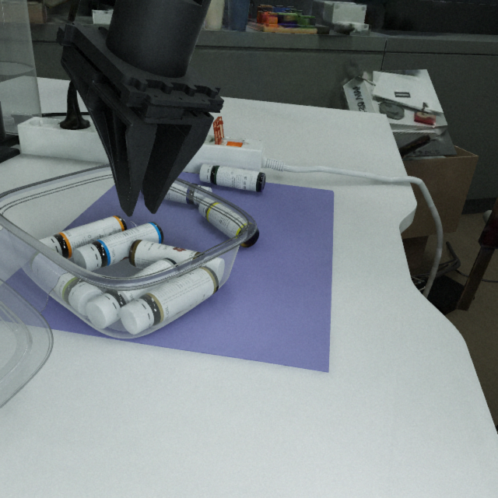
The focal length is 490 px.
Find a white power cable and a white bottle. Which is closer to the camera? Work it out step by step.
White power cable: pixel (431, 207), depth ~ 67.2 cm
White bottle: pixel (235, 175), depth ~ 58.4 cm
Compare the depths: 58.4 < 67.2
Answer: white bottle
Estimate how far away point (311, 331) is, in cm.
36.3
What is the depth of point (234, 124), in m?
0.863
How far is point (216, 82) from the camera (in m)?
1.745
